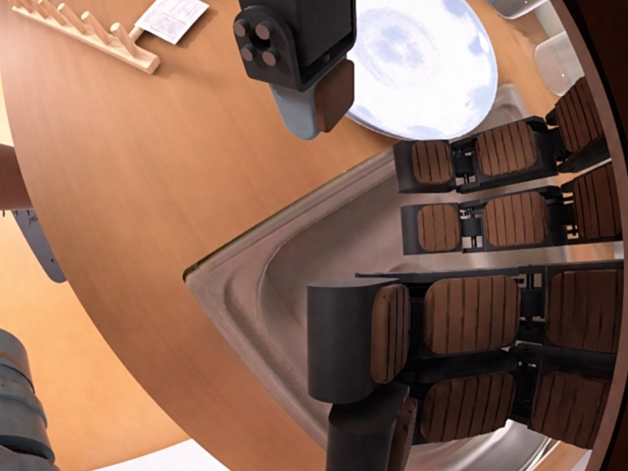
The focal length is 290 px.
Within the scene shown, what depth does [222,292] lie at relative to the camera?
0.755 feet

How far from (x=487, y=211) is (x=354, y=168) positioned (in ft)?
0.508

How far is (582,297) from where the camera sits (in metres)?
0.043

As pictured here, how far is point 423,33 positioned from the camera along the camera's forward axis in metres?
0.224

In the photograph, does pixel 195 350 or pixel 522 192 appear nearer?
pixel 522 192

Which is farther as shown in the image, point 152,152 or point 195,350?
point 195,350

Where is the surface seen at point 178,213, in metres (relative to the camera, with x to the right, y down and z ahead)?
(-0.111, -0.018, 0.218)

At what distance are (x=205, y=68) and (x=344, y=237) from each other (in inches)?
11.74

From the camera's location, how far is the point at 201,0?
0.651 feet

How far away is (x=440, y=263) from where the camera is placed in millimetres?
465

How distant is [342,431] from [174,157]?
23.1 centimetres

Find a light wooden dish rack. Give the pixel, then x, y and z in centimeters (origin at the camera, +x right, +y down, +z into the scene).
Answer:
[178,10], at (-12.4, -20.5, 18.7)

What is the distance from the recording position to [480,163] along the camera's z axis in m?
0.095

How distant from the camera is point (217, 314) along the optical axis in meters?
0.228

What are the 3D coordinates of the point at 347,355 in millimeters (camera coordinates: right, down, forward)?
(5, 19, 42)

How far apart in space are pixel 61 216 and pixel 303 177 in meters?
0.229

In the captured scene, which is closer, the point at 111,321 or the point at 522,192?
the point at 522,192

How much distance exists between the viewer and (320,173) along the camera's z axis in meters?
0.236
